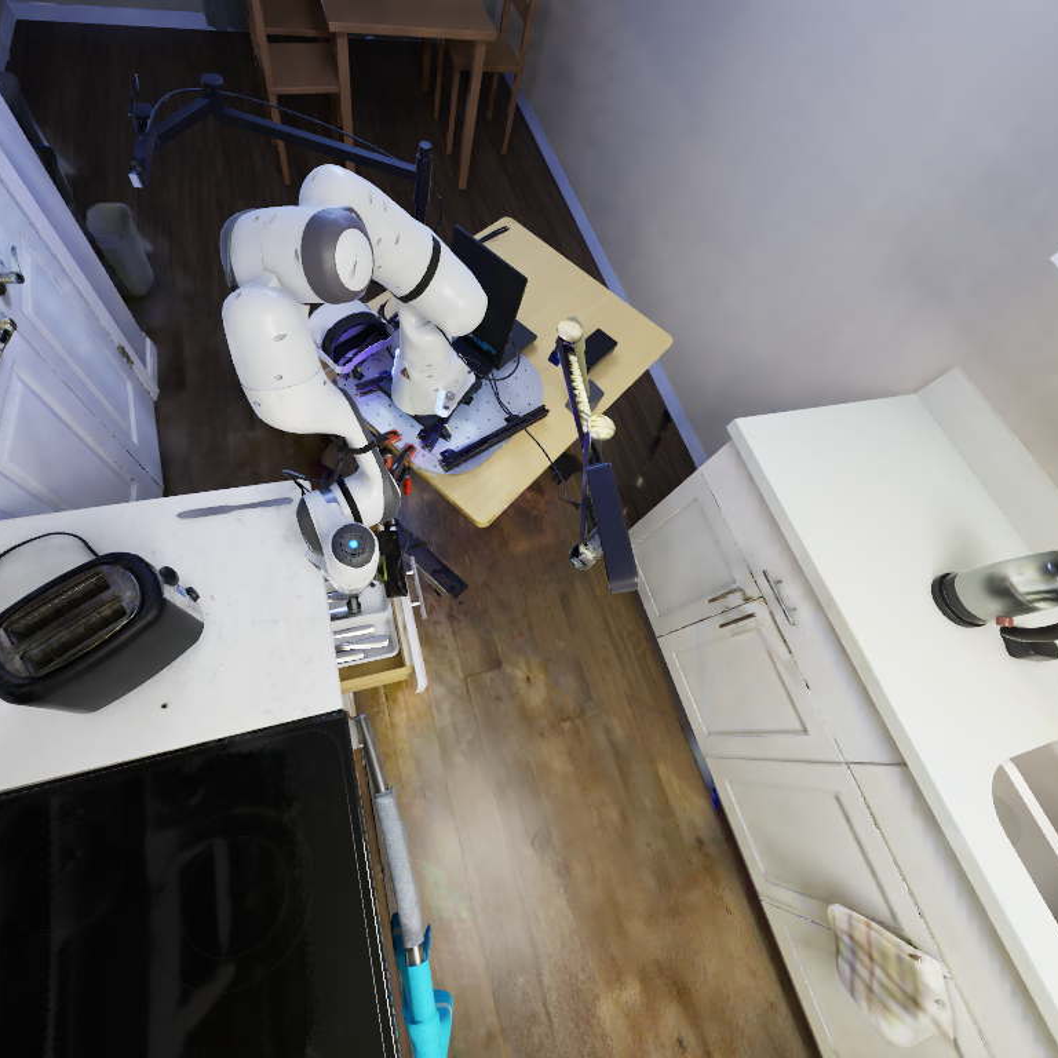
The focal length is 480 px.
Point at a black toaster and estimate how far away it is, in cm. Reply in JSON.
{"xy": [101, 612], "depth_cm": 71.2}
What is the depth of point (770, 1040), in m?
1.494
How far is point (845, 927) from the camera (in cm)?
119.6
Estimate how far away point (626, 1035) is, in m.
1.452
